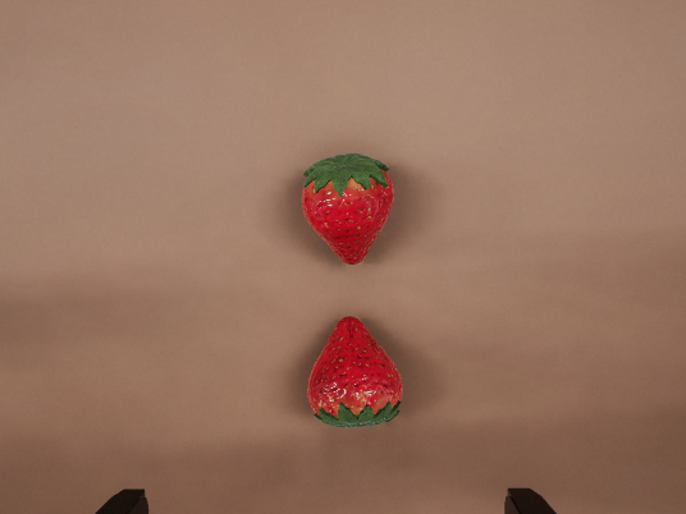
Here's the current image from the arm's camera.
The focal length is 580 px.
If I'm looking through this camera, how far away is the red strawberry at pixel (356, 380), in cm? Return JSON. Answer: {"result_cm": 19.4}
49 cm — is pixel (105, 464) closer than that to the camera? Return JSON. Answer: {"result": true}
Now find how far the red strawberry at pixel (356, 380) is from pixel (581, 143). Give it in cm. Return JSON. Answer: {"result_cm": 11.8}
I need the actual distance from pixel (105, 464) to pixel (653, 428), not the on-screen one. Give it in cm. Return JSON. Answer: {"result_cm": 21.6}
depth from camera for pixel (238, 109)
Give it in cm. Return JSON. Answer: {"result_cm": 21.4}
